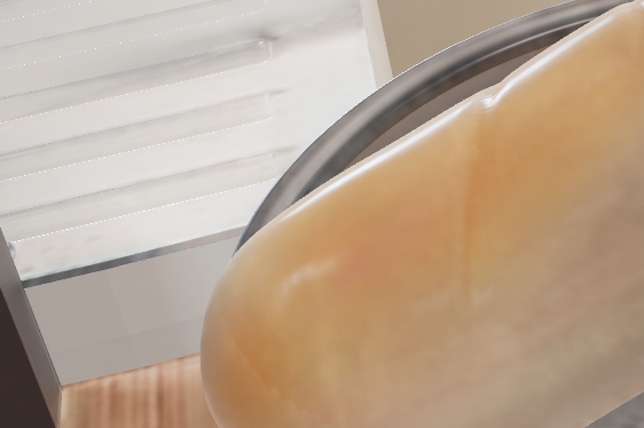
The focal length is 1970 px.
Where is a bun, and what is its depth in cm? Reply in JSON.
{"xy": [395, 301], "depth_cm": 16.6}
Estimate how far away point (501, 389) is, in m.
0.17
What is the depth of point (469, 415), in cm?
16.7
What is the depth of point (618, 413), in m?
0.22
